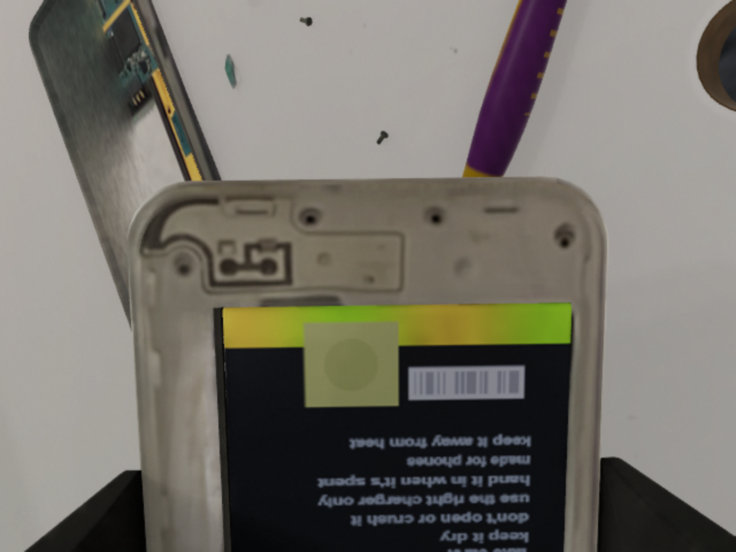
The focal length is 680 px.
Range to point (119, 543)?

It's roughly 95 mm from the lens.

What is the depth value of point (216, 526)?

Depth: 105 mm.

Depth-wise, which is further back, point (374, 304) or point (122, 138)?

Point (122, 138) is deeper.

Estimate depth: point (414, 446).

103 mm, roughly.

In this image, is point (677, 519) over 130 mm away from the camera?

no

